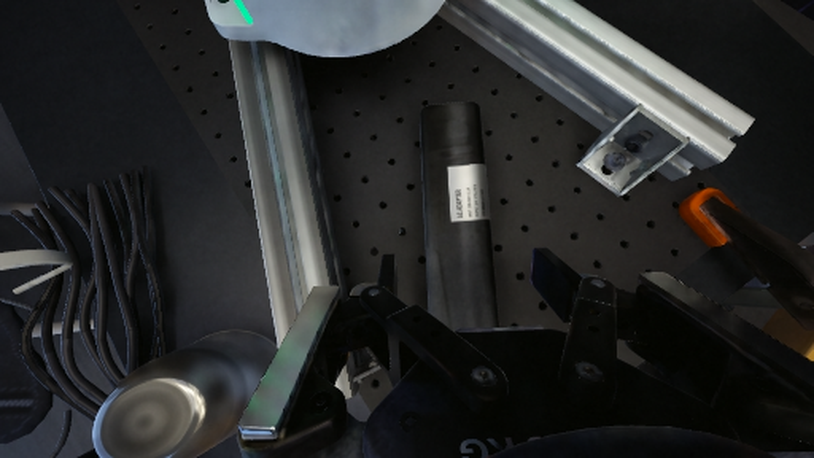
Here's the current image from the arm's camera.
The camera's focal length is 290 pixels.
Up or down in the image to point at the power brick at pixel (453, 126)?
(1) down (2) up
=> (2)
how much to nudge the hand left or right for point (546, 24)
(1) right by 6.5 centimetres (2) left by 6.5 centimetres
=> (1)
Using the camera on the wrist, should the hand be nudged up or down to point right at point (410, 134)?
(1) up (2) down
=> (1)
